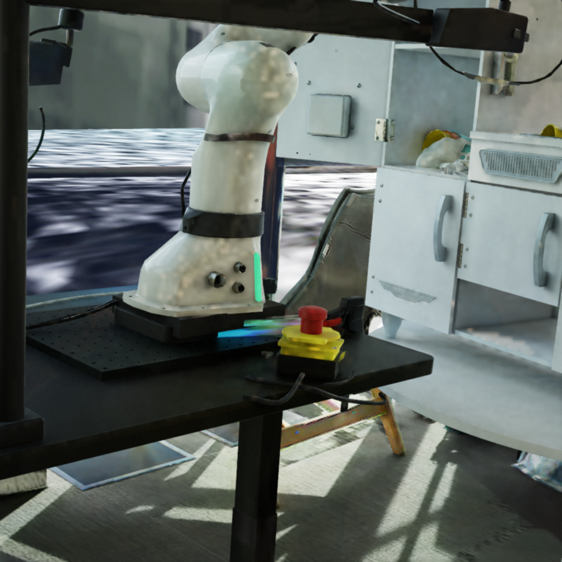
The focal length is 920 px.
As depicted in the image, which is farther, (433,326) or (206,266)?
(433,326)

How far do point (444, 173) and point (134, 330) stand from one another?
733 mm

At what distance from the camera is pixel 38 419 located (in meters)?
0.930

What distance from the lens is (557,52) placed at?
69.17 inches

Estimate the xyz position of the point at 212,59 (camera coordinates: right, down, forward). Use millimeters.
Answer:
(-98, -316, 1308)

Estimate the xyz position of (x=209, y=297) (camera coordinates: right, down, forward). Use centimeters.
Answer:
(-10.4, 2.4, 133.2)

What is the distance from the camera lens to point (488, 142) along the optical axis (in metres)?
1.642

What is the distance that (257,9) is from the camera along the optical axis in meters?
0.928

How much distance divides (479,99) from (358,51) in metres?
0.334

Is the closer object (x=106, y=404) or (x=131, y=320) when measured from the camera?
(x=106, y=404)

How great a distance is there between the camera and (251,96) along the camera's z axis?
4.105 ft

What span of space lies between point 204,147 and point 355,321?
15.50 inches

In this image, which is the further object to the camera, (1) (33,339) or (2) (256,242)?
(2) (256,242)

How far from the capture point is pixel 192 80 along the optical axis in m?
1.355

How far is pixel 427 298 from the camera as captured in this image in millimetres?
1790

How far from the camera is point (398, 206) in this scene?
1846 millimetres

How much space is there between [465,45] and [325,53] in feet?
3.106
